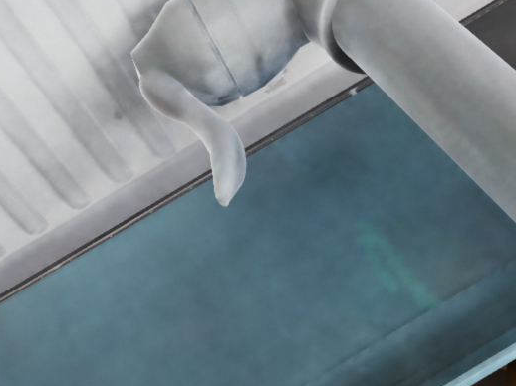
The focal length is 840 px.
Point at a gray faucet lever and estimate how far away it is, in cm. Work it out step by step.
Pixel: (208, 57)
Edges: (174, 120), (301, 29)
Size in the image = √((301 − 174)² + (120 − 29)²) = 156 px
Real size ≈ 4.4 cm
Depth = focal length × real size ÷ size in the image = 840 × 4.4 ÷ 156 = 23.7 cm
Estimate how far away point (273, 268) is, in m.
0.216
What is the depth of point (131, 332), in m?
0.221
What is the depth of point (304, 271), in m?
0.210
